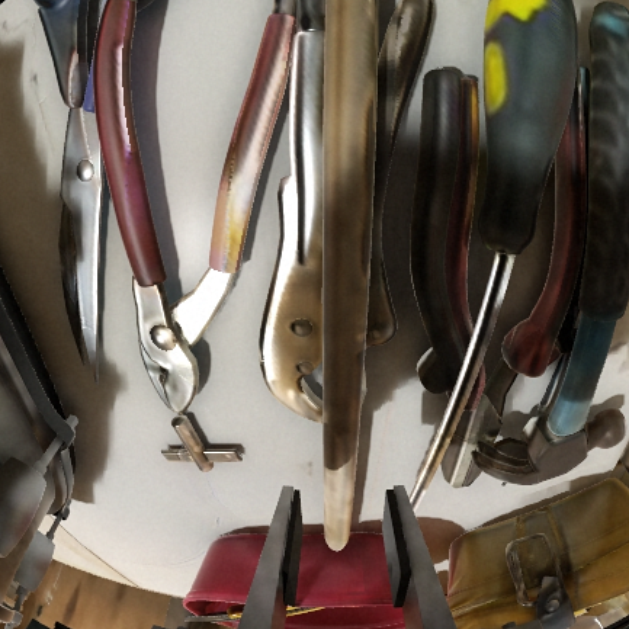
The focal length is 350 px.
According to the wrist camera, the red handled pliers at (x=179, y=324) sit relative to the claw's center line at 7 cm up.
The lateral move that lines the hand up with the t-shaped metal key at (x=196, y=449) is 8 cm left.
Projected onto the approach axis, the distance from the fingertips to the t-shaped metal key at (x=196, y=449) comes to 4 cm.
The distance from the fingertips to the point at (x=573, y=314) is 12 cm.
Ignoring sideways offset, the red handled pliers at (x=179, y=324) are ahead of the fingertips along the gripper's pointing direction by 2 cm.
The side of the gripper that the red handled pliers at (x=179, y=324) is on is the left.
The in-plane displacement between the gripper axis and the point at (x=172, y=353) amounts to 7 cm left and 6 cm up.
